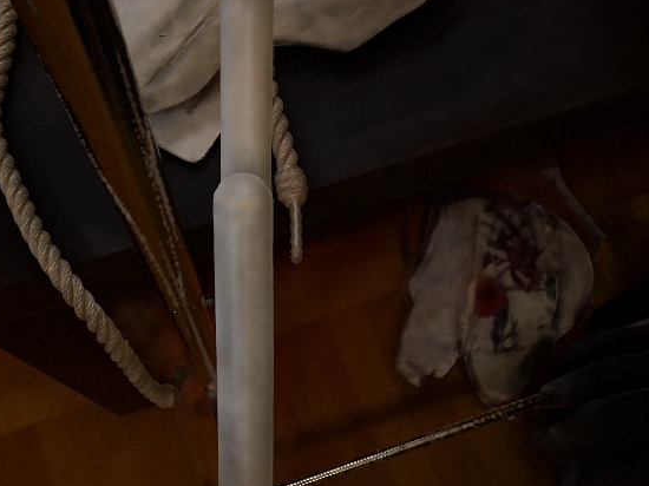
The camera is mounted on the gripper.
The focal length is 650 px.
How wide is the crumpled patterned cloth near (x=482, y=287), so I know how far to open the claw (m)?
Just about 0.20 meters.

Give me the range from the camera to the crumpled patterned cloth near (x=482, y=287). I need it in m.
It's 0.77 meters away.

Length of the straight line joining the clothes rack near (x=90, y=59) and the rope near (x=107, y=328) (m)?
approx 0.19 meters

distance from camera to the white clothes hanger near (x=248, y=77) (m)?
I'd estimate 0.08 meters.

